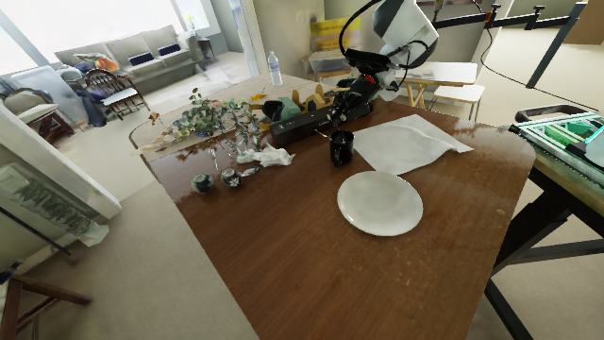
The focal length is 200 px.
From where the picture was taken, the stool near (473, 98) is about 1641mm away.
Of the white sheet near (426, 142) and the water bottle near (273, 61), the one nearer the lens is the white sheet.
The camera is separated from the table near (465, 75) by 1384mm.
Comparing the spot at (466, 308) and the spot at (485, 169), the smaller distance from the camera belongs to the spot at (466, 308).
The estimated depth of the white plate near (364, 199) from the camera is 580mm.
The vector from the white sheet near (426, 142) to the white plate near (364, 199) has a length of 362mm.
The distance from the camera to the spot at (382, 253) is 483mm.
